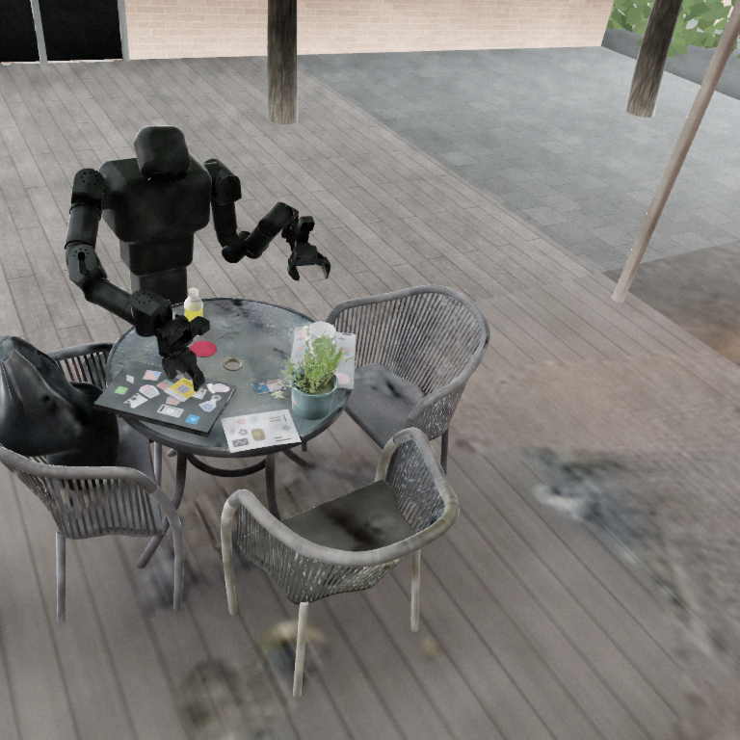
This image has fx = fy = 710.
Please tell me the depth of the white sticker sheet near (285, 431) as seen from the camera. 2.11 m
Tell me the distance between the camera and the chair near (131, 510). 2.06 m
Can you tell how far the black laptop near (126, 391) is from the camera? 2.11 m
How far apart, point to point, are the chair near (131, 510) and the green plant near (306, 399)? 0.60 m
